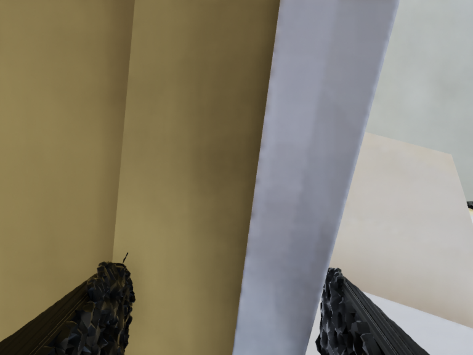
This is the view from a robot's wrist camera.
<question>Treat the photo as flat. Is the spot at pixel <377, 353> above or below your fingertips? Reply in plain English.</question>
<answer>The spot at pixel <377, 353> appears below the fingertips in the photo.</answer>
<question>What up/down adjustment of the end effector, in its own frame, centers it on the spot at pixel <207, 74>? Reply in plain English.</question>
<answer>The gripper's vertical error to the spot at pixel <207, 74>, expressed in its own frame, is 1.6 inches up.</answer>
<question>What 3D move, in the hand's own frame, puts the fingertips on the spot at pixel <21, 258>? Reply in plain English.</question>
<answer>Shift 3.4 inches to the left, 1.7 inches down and 2.4 inches forward.</answer>
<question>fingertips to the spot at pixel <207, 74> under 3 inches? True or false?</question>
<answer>True.</answer>
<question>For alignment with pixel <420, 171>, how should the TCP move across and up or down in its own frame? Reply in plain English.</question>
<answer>In the gripper's frame, pointing the fingers straight at pixel <420, 171> calls for a shift of 7.7 inches to the right and 6.3 inches down.</answer>
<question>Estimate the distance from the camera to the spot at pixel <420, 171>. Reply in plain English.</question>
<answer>18.8 inches or so.</answer>
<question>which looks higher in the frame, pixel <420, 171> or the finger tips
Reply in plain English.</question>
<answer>In the frame, pixel <420, 171> appears higher than the finger tips.</answer>
